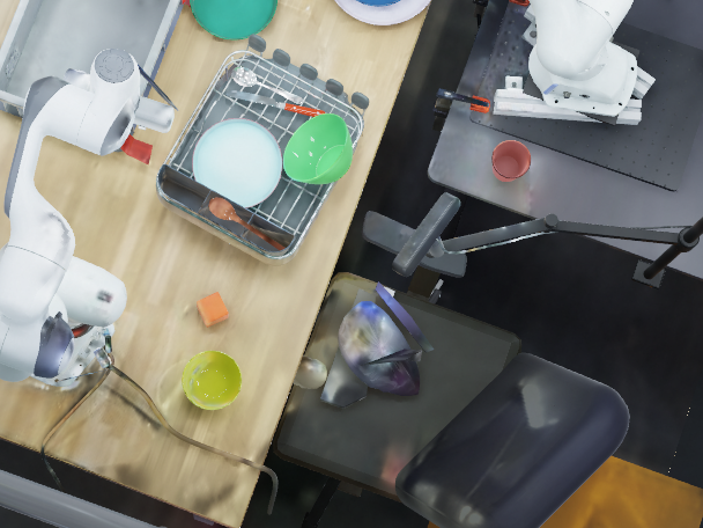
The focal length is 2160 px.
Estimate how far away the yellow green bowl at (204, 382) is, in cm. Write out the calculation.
True size ≈ 12.0 cm
Edge pixels: (181, 380), (241, 380)
Size in pixels = 241 − 181 = 60 px
Distance from the camera = focal length × true size ÷ size in pixels = 2160 × 12.0 ÷ 60 = 432.0 cm
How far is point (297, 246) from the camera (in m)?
4.329
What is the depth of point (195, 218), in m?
4.330
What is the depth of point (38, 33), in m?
4.498
